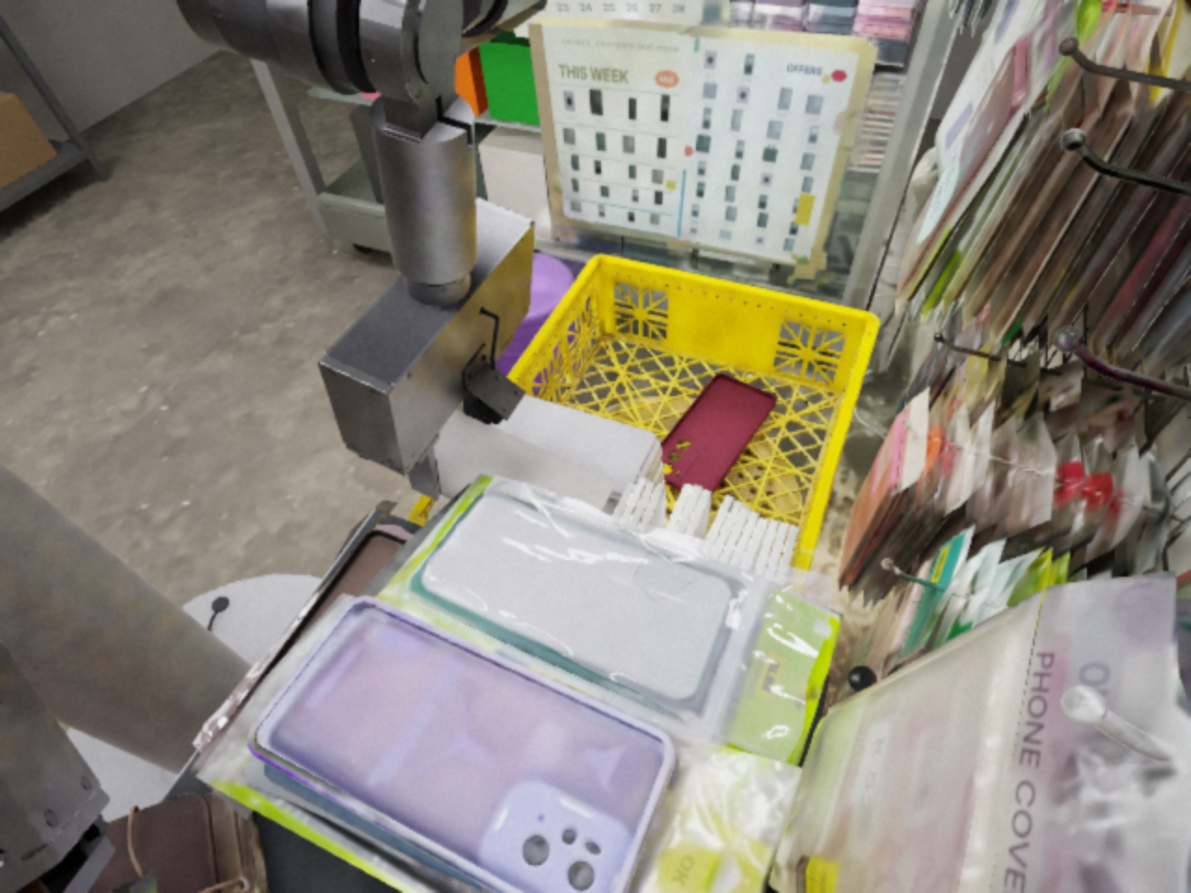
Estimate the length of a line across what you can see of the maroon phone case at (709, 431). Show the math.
Physical span: about 7.9 cm
Edge pixels: (683, 414), (740, 453)
Span in pixels = sqrt((740 - 683)^2 + (453 - 414)^2) = 69 px
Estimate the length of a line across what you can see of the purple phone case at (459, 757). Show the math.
Physical span: about 17.6 cm
Edge pixels: (288, 678), (645, 842)
Span in pixels = sqrt((645 - 288)^2 + (842 - 678)^2) = 393 px
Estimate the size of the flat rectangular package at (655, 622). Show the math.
Physical span: about 20.1 cm
Edge pixels: (433, 555), (811, 670)
Span in pixels = sqrt((811 - 433)^2 + (670 - 555)^2) = 395 px
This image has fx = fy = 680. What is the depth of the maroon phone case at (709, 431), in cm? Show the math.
Distance from the camera = focal length * physical span / span in pixels = 680 * 7.9 / 69 = 77.9 cm
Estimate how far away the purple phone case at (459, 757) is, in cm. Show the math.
Distance from the camera = focal length * physical span / span in pixels = 680 * 17.6 / 393 = 30.5 cm
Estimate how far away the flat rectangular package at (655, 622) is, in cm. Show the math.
Distance from the camera = focal length * physical span / span in pixels = 680 * 20.1 / 395 = 34.6 cm
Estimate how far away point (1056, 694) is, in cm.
17.1
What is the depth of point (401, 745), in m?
0.297
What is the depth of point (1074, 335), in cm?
20.4
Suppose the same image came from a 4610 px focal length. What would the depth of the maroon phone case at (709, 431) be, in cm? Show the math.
Distance from the camera = focal length * physical span / span in pixels = 4610 * 7.9 / 69 = 527.8 cm
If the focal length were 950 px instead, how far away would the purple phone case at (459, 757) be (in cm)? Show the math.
Distance from the camera = focal length * physical span / span in pixels = 950 * 17.6 / 393 = 42.5 cm
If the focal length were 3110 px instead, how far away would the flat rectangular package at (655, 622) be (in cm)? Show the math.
Distance from the camera = focal length * physical span / span in pixels = 3110 * 20.1 / 395 = 158.3 cm
